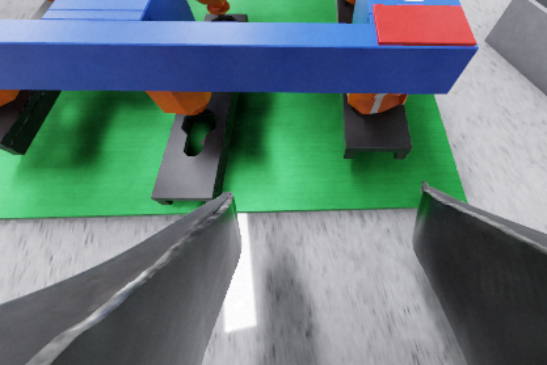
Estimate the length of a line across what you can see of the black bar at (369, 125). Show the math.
Physical size ≈ 3.0 cm
Endpoints: (341, 125), (409, 127)
Size in the image = √((409 − 341)² + (127 − 125)²) = 68 px
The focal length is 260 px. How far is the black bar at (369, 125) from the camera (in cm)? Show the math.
Distance from the camera = focal length × physical size ÷ size in the image = 260 × 3.0 ÷ 68 = 11.5 cm
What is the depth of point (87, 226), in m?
0.126
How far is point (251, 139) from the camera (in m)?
0.143
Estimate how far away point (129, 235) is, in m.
0.124
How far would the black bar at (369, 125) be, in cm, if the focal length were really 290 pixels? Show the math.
Distance from the camera = focal length × physical size ÷ size in the image = 290 × 3.0 ÷ 68 = 12.8 cm
